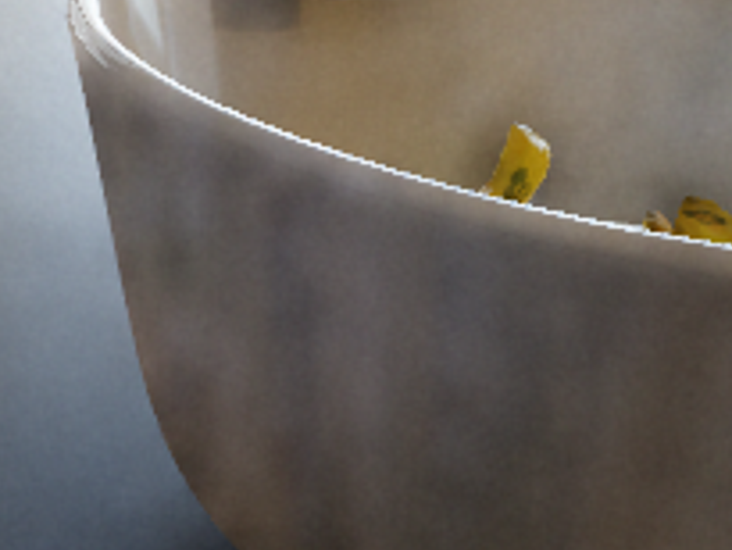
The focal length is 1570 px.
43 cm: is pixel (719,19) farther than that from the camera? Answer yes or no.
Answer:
No.
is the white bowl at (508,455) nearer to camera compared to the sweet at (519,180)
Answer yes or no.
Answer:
Yes.
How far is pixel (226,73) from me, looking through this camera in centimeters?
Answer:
About 24.9 cm.
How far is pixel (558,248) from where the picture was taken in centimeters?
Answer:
About 14.0 cm.
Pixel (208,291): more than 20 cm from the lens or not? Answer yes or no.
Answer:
No.
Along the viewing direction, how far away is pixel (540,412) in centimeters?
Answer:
About 15.1 cm.
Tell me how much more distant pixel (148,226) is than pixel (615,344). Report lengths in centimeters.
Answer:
About 3.3 cm.
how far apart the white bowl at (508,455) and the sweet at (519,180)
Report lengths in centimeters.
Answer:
About 11.5 cm.
